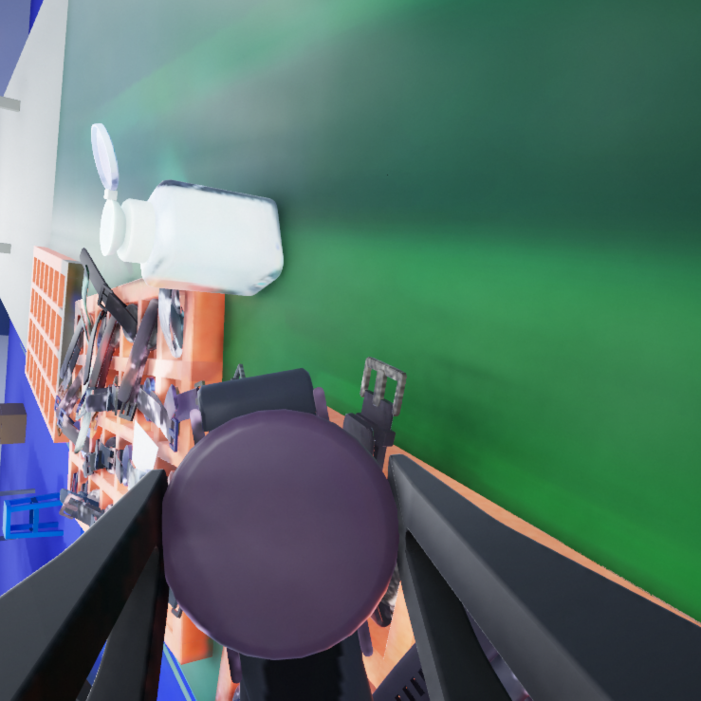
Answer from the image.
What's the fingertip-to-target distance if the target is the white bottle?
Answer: 26.9cm from the fingertips.
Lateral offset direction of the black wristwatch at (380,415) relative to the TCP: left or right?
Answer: Right.
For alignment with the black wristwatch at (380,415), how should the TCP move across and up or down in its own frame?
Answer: Go 4.9cm right and 6.0cm down.
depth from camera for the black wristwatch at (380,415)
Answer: About 23.9cm from the camera.
